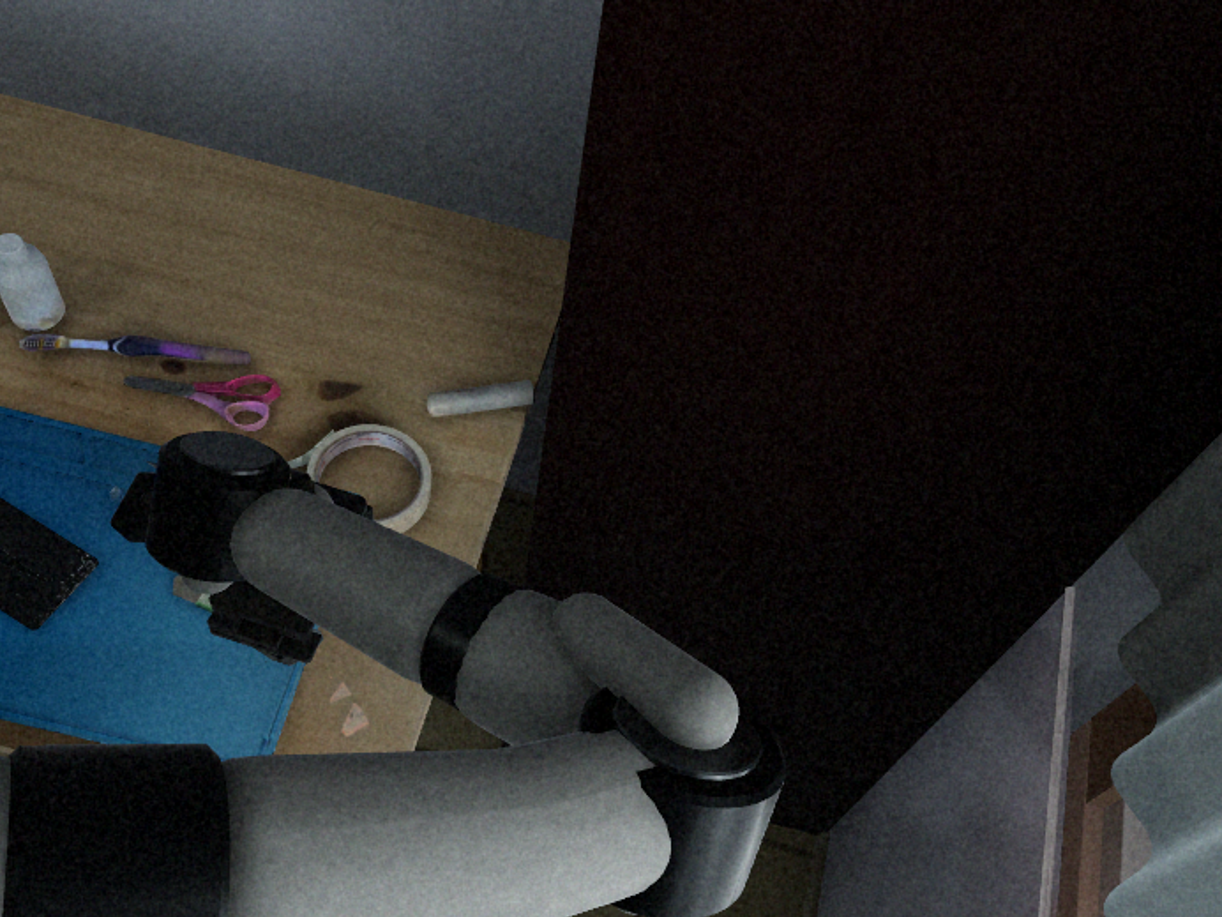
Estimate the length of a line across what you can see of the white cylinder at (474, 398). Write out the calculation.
Actual span ≈ 9.3 cm
Opposite edges: (427, 405), (535, 391)
Span in the image = √((535 - 427)² + (405 - 391)²) = 109 px
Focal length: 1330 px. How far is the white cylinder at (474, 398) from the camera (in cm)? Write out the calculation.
Distance = focal length × actual span / span in the image = 1330 × 9.3 / 109 = 113.5 cm
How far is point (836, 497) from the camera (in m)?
1.112
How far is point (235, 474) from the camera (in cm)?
64.7
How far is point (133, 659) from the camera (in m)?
1.003
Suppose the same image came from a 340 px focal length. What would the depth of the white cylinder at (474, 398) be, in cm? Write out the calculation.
Distance = focal length × actual span / span in the image = 340 × 9.3 / 109 = 29.0 cm
